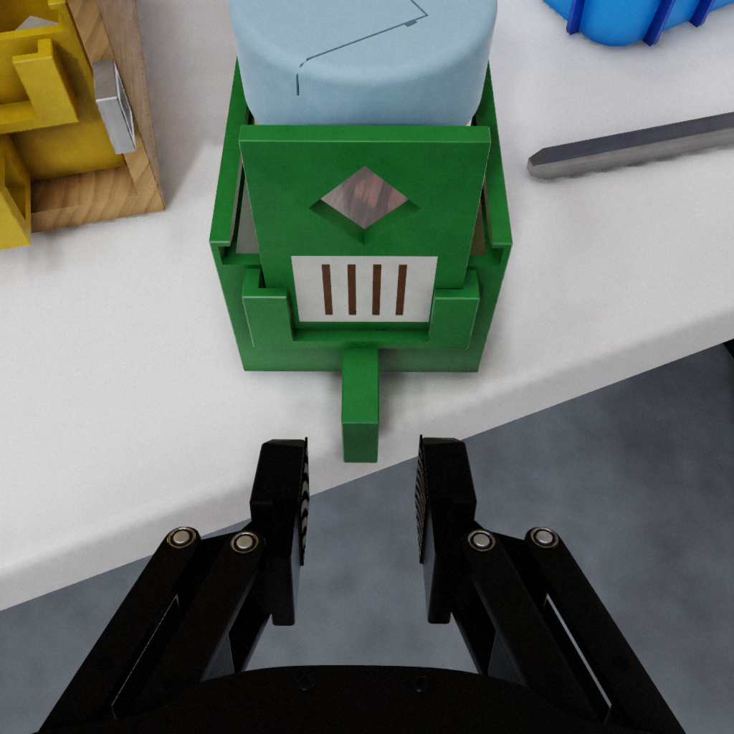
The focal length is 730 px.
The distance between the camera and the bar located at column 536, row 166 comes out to 21.7 cm.
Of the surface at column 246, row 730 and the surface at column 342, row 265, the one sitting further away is the surface at column 342, row 265.
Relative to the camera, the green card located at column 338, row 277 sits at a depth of 14.4 cm.
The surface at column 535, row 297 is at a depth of 19.9 cm.
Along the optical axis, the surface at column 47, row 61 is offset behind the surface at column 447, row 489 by 4.1 cm.
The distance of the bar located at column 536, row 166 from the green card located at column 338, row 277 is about 10.1 cm.
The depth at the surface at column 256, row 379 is 18.5 cm.
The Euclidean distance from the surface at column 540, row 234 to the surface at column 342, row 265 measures 9.1 cm.
